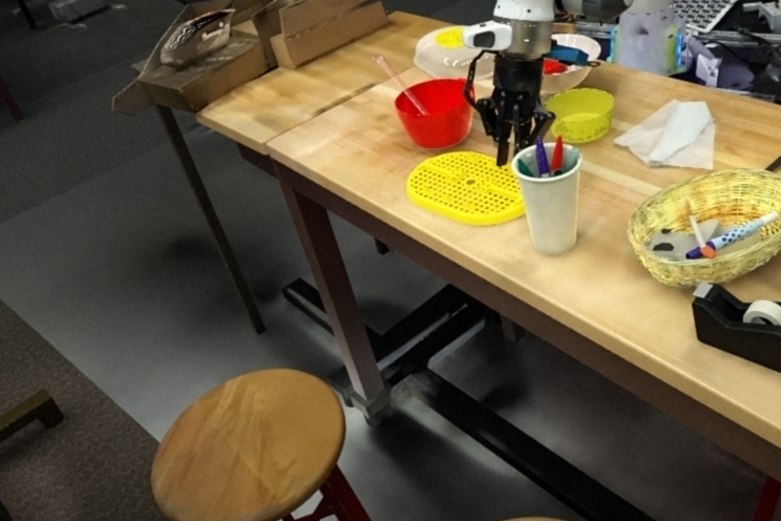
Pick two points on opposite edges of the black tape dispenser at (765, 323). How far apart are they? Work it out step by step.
Real span ≈ 7.3 cm
Opposite edges: (751, 362), (774, 301)
Apparent span = sqrt((774 - 751)^2 + (362 - 301)^2) = 65 px
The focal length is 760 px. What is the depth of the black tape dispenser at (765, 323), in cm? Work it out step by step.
Depth = focal length * real span / apparent span = 760 * 7.3 / 65 = 85.4 cm
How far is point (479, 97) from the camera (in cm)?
146.0
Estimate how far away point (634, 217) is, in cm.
96.8
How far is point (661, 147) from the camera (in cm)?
119.1
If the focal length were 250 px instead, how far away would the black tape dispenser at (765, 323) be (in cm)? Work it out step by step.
Depth = focal length * real span / apparent span = 250 * 7.3 / 65 = 28.1 cm
